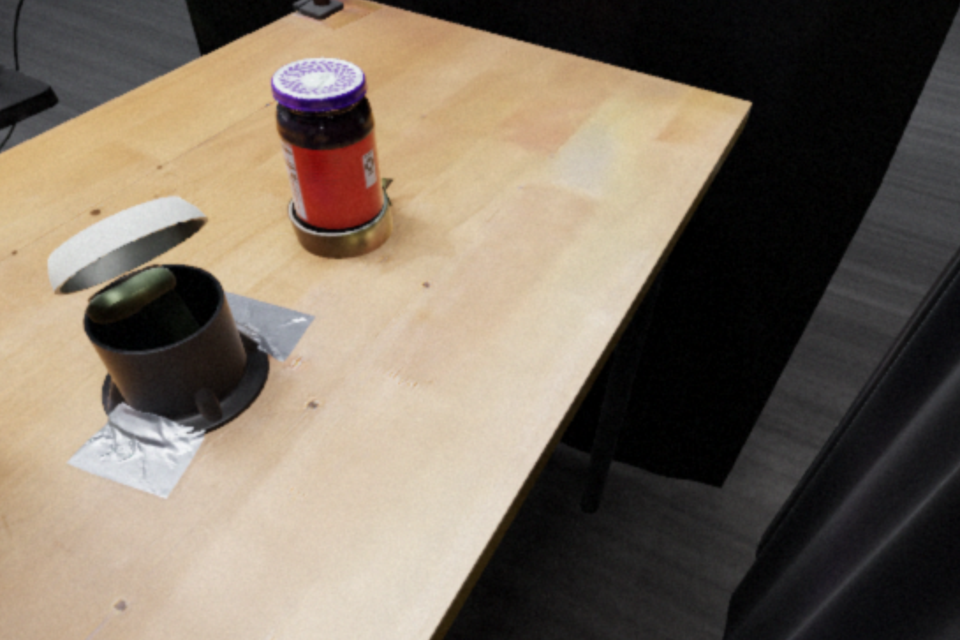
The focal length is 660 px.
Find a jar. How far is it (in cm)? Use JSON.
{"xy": [317, 161], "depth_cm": 47.9}
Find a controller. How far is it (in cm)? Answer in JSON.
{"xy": [113, 238], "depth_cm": 33.1}
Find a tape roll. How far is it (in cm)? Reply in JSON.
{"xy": [344, 249], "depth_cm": 53.1}
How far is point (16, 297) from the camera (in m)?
0.49
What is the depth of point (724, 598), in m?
1.25
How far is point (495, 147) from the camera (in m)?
0.67
